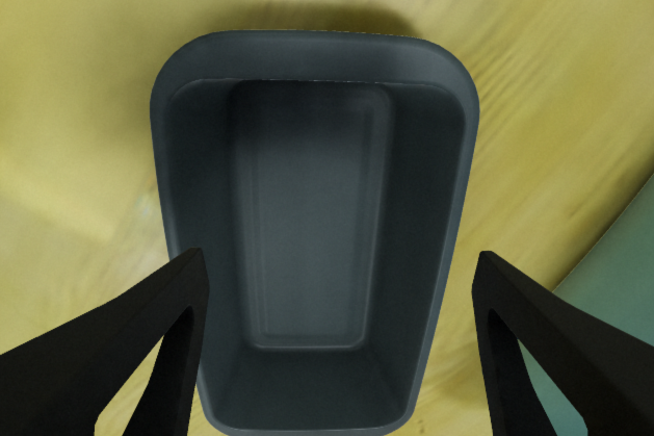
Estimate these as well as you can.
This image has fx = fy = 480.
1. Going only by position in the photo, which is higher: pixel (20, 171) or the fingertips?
In the photo, pixel (20, 171) appears higher than the fingertips.
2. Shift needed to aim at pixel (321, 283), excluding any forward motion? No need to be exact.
Left by 1 centimetre, down by 13 centimetres.
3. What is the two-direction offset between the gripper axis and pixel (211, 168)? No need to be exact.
The gripper should go 6 centimetres to the left and 3 centimetres down.
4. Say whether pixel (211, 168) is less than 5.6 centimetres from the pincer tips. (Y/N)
N.
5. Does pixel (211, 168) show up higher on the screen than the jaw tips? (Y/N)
Y.
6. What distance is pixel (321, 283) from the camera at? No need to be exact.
29 centimetres.
